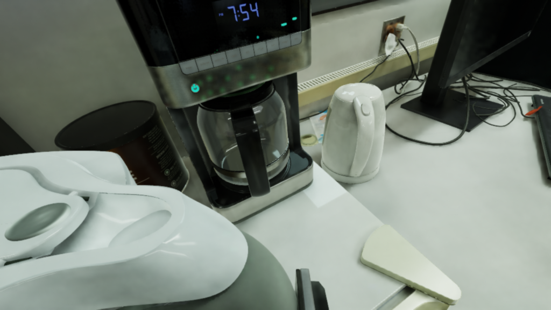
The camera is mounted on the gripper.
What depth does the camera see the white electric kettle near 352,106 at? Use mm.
Looks like 489mm.
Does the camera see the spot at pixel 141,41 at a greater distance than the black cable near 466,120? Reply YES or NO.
NO
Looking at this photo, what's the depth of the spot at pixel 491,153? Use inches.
Looks like 24.7in.
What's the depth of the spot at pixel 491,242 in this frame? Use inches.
Depth: 17.4in.
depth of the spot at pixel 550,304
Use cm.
Roughly 35.9cm from the viewpoint.
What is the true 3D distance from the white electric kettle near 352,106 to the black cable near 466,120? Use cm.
Roughly 48.3cm in a straight line.
